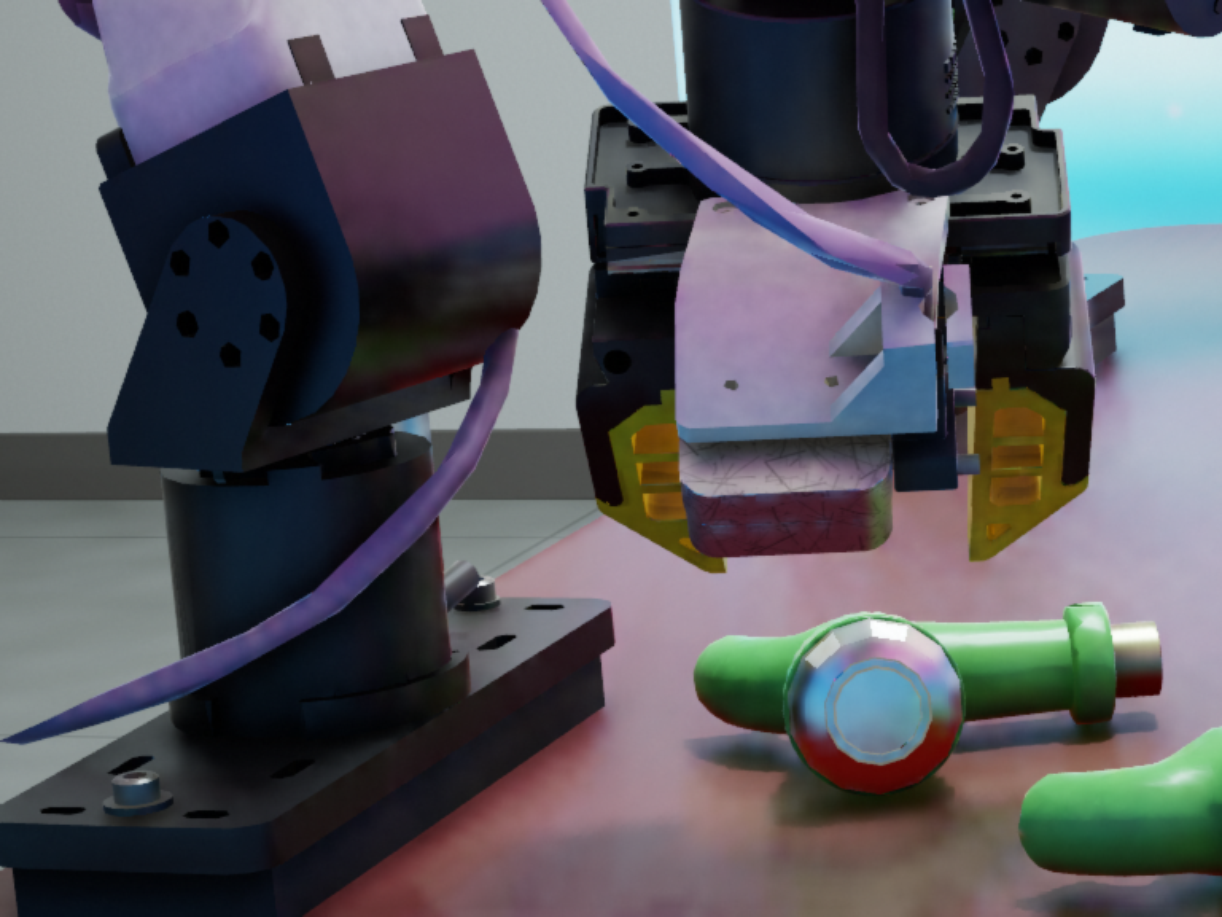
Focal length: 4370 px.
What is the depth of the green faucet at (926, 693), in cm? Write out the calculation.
Real size ≈ 10.0 cm
Opposite edges: (741, 727), (1161, 652)
Size in pixels = √((1161 - 741)² + (727 - 652)²) = 427 px
Depth = focal length · real size / size in pixels = 4370 · 10.0 / 427 = 102.3 cm
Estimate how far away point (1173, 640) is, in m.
1.11
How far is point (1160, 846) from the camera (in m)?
0.89
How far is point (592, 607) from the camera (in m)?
1.09
